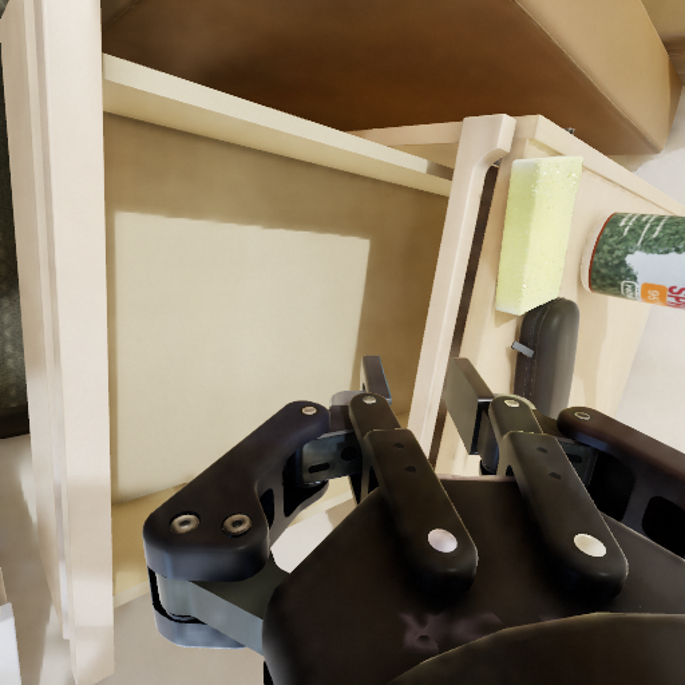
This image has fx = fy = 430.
(1) As the gripper's camera sees it, which way, up or down, to aim at the yellow-green sponge? Answer in a sentence.
Solution: From the wrist cam's viewpoint, getting the tool on the yellow-green sponge means going up.
(2) Would the spot at 66,497 remain out ahead of the end effector after it moves 2 inches forward? Return a boolean.
Solution: False
(3) For alignment with the yellow-green sponge, what lateral step should the arm take? Answer in a sentence.
Solution: The sideways correction needed to align the end effector with the yellow-green sponge is 5.0 inches to the right.
(4) In the camera's picture, would you move the gripper up or down to point at the spot at 145,388? Answer in a sentence.
Solution: Judging by the wrist camera, the tool tip reaches alignment with the spot at 145,388 by moving down.
(5) To line the tool tip up with the spot at 66,497, do you move up or down in the image? Answer in a sentence.
Solution: In the camera picture, the vertical way to aim at the spot at 66,497 is down.
(6) What's the horizontal offset of the spot at 66,497 from the tool tip in this view? Answer in a sentence.
Solution: The off-center distance of the spot at 66,497 from the gripper centerline is 7.0 inches to the left.
(7) How far do I shift left or right to line up with the spot at 145,388? Answer in a sentence.
Solution: Compared with the fingertips, the spot at 145,388 sits off to the side by 7.7 inches to the left.
